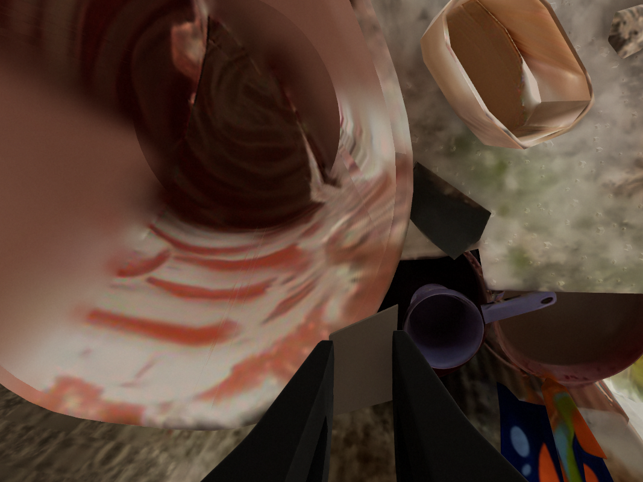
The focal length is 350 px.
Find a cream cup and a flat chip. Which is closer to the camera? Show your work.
Cream cup: pixel (498, 64), depth ≈ 26.4 cm
Flat chip: pixel (363, 384), depth ≈ 8.2 cm
Comparison: 8.2 < 26.4
Answer: flat chip
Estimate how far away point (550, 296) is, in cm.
60.7
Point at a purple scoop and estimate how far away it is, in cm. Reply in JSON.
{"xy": [453, 332], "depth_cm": 71.6}
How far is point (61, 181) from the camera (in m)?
0.21
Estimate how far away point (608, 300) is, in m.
0.76
